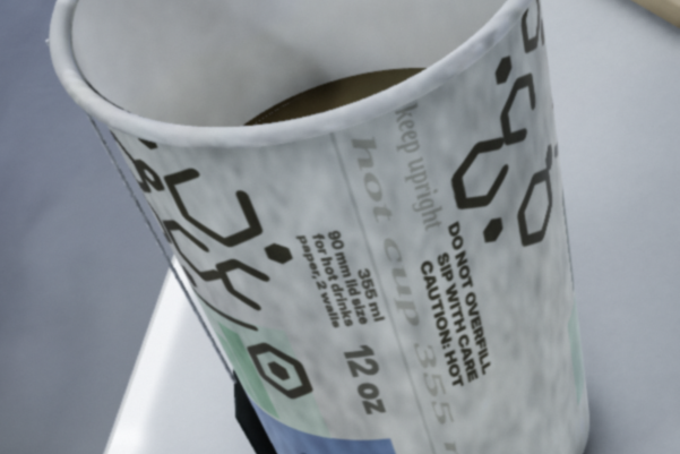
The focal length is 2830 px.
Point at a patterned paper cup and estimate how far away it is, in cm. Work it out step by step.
Location: (334, 155)
Edges: (152, 236), (565, 206)
Span in pixels = sqrt((565 - 152)**2 + (236 - 206)**2) = 414 px
Real span ~ 7.4 cm
Distance = focal length * real span / span in pixels = 2830 * 7.4 / 414 = 50.6 cm
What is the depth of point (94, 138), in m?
2.171
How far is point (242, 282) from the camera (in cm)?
49.2
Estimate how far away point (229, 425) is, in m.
0.580
